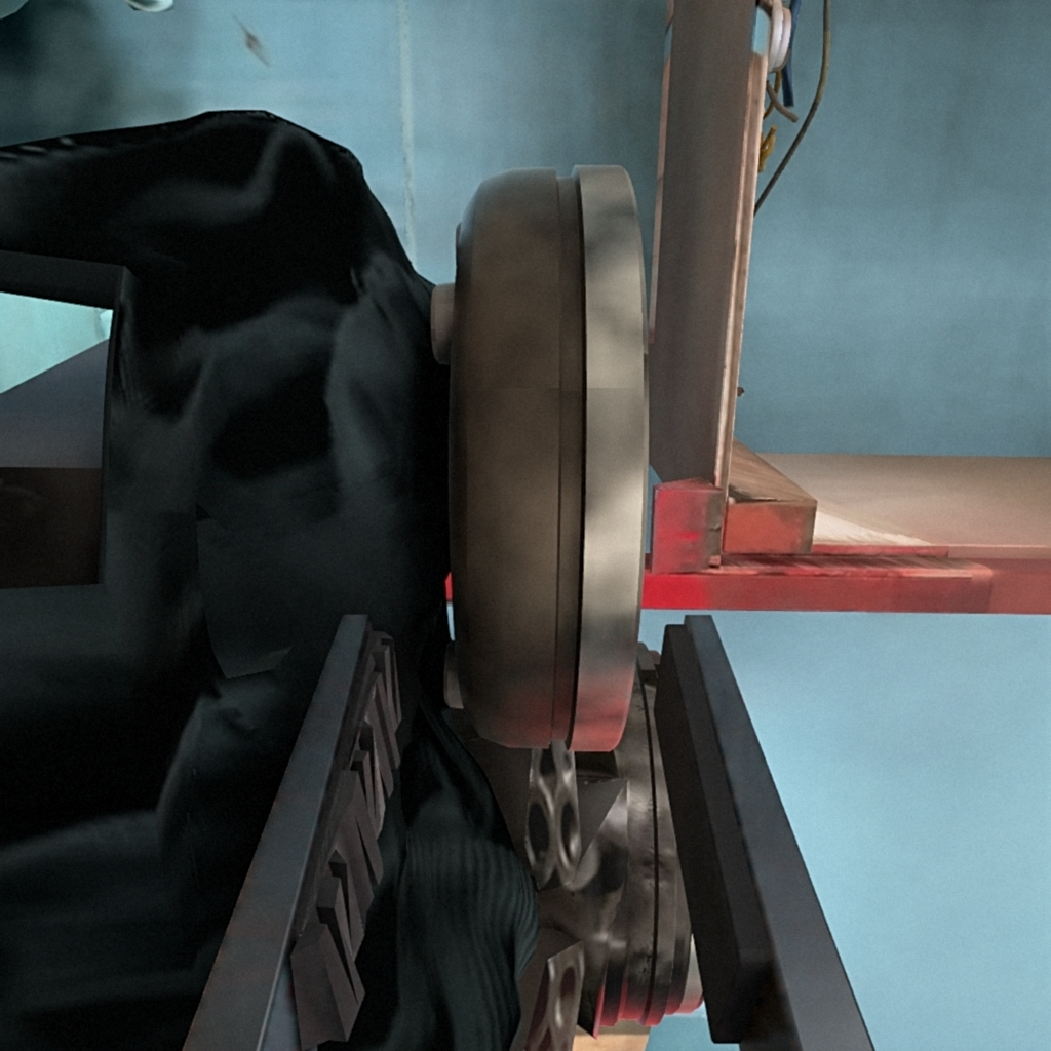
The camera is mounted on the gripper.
**Question:** How wide does the round metal cover located at column 506, row 327 measure?
**Answer:** 30 mm

**Question:** How far from the camera would you say the round metal cover located at column 506, row 327 is?
**Answer:** 114 mm

**Question:** The round metal cover located at column 506, row 327 — how long is it?
**Answer:** 99 mm

